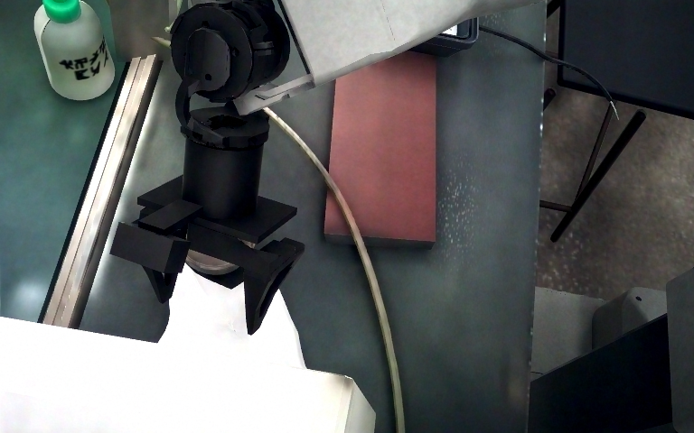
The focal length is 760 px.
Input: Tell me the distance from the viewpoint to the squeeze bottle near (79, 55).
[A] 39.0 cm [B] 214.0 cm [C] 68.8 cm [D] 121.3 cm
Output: [C] 68.8 cm
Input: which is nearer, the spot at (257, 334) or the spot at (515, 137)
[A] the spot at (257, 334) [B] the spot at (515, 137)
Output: [A] the spot at (257, 334)
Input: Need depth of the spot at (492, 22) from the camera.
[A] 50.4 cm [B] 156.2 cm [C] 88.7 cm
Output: [C] 88.7 cm
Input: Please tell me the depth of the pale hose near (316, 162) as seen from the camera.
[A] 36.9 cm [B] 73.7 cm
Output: [B] 73.7 cm
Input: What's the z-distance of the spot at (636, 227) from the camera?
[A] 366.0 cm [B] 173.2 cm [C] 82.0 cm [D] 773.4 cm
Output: [B] 173.2 cm
